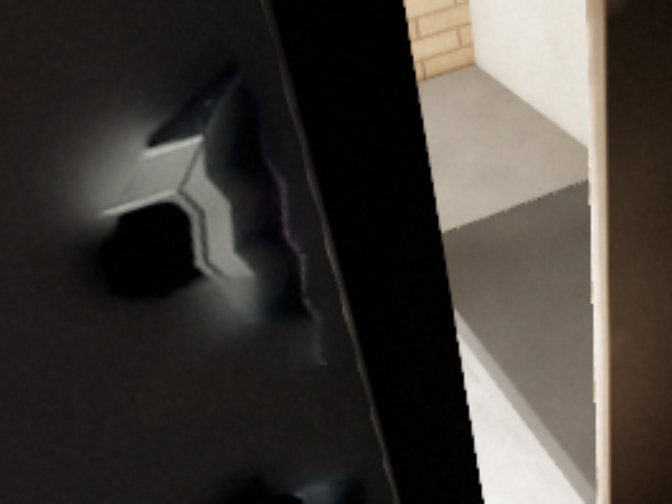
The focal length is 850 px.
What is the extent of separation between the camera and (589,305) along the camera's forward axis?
5.022 feet

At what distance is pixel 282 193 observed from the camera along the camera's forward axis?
2.230 feet

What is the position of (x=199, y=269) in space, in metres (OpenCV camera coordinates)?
(-0.106, 0.016, 0.681)

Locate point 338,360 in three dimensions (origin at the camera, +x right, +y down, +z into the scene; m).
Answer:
(0.004, 0.101, 0.774)

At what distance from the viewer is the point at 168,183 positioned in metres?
0.64

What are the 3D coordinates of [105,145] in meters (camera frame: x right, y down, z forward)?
(-0.160, -0.072, 0.618)

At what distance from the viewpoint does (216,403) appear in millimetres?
752

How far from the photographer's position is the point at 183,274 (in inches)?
26.74

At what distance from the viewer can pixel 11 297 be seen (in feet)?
2.13

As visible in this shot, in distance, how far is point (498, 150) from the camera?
204.8cm

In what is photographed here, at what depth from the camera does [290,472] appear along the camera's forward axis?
2.720 ft

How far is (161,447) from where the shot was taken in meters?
0.77
